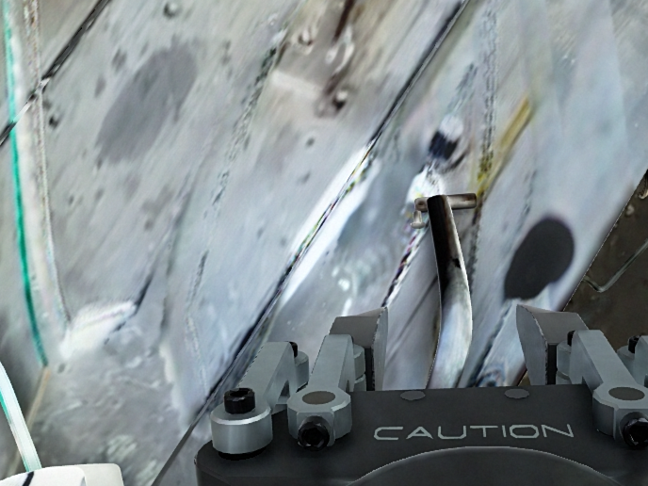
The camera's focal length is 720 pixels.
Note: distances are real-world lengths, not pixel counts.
<question>Distance, the spot at pixel (411, 319) to the spot at pixel (512, 232)?</question>
<answer>About 52 mm.</answer>
<question>From where this photo was taken, how far away is the bent metal rod @ (447, 263)?</question>
<answer>About 263 mm.</answer>
<question>Tell me how far into the scene the spot at pixel (481, 465) sits, measured from the camera.</question>
<answer>About 85 mm.</answer>
<question>Looking at this photo, what's the depth of the spot at pixel (467, 402)?</question>
<answer>About 134 mm.</answer>
<question>What distance separates the spot at pixel (284, 323) from the camera?</question>
<answer>About 282 mm.</answer>
<question>distance from camera to the spot at pixel (555, 271)?</question>
<answer>About 270 mm.</answer>
<question>Depth estimate for the spot at pixel (411, 319), please.</question>
<answer>About 274 mm.</answer>
<question>What's the distance from my viewpoint to the spot at pixel (565, 156)?</question>
<answer>About 280 mm.</answer>
